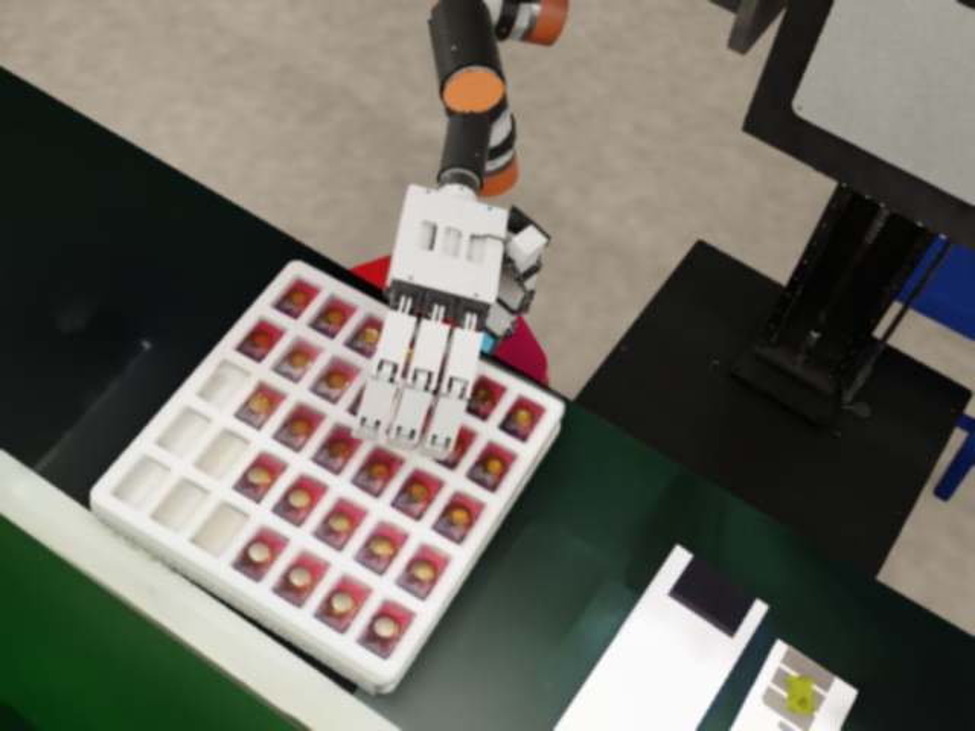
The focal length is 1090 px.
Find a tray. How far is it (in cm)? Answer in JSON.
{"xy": [457, 588], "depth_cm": 112.0}
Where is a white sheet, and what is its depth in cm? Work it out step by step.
Position in the image: (674, 660)
Endpoints: (615, 637), (712, 700)
Apparent size = √((712 - 615)² + (700 - 637)²) = 116 px
True size ≈ 11.3 cm
Distance from the camera = focal length × true size / apparent size = 1090 × 11.3 / 116 = 106.2 cm
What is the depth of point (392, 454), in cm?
115.9
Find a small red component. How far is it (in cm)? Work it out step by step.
Position in the image: (265, 553)
Endpoints: (244, 575), (274, 534)
Apparent size = √((274 - 244)² + (575 - 534)²) = 51 px
True size ≈ 5.0 cm
Distance from the camera = focal length × true size / apparent size = 1090 × 5.0 / 51 = 106.9 cm
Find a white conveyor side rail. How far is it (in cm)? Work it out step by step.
Position in the image: (165, 590)
Endpoints: (169, 635), (201, 589)
Apparent size = √((201 - 169)² + (635 - 589)²) = 56 px
True size ≈ 5.4 cm
Distance from the camera = focal length × true size / apparent size = 1090 × 5.4 / 56 = 105.1 cm
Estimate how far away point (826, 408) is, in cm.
171.2
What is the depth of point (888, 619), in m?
1.14
